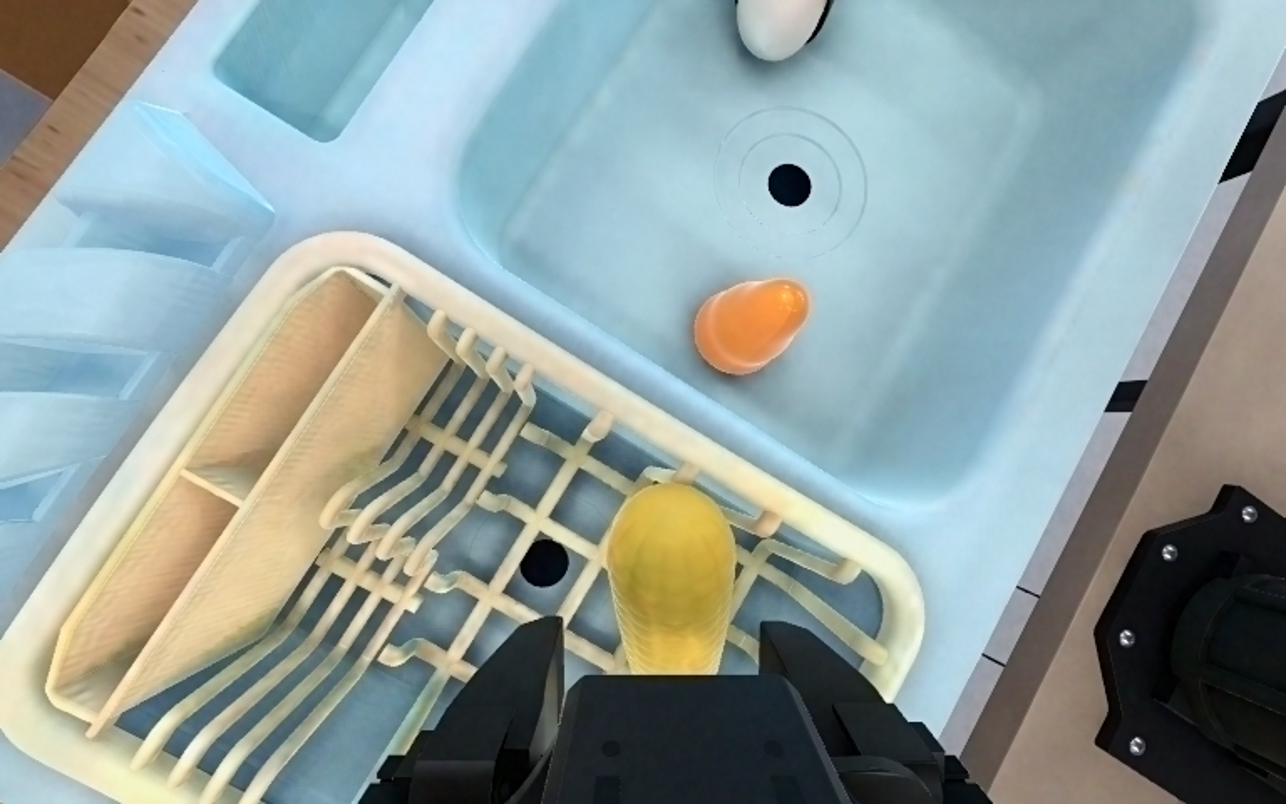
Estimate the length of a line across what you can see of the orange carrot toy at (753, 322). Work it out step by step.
True size ≈ 2.6 cm
Edge pixels: (736, 286), (771, 358)
Size in the image = √((771 - 736)² + (358 - 286)²) = 80 px
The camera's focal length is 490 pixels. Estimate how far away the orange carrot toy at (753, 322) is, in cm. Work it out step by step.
Distance = focal length · true size / size in the image = 490 · 2.6 / 80 = 15.9 cm
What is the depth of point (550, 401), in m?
0.176
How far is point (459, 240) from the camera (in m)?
0.124
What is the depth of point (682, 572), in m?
0.109
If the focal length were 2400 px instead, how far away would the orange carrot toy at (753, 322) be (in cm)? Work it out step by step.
Distance = focal length · true size / size in the image = 2400 · 2.6 / 80 = 78.0 cm
